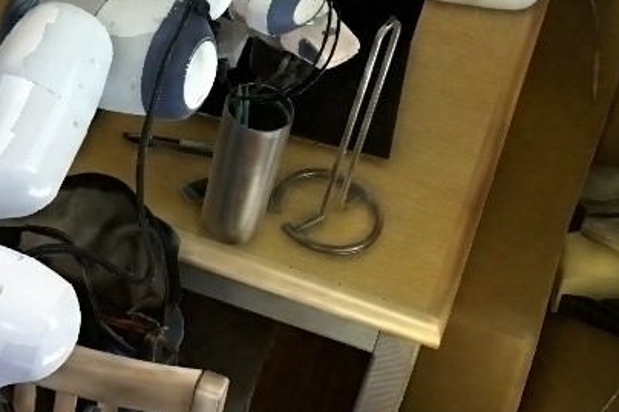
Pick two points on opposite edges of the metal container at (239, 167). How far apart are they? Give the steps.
Actual span ≈ 7.5 cm
Endpoints: (211, 161), (275, 175)
Span in the image = sqrt((275 - 211)^2 + (175 - 161)^2) = 66 px
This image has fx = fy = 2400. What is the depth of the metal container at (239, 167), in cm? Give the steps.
Distance = focal length * actual span / span in the image = 2400 * 7.5 / 66 = 272.7 cm
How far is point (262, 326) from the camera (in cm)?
312.1
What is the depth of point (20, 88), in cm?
215.9
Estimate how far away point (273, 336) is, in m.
3.12
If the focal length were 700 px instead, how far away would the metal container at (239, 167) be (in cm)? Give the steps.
Distance = focal length * actual span / span in the image = 700 * 7.5 / 66 = 79.5 cm
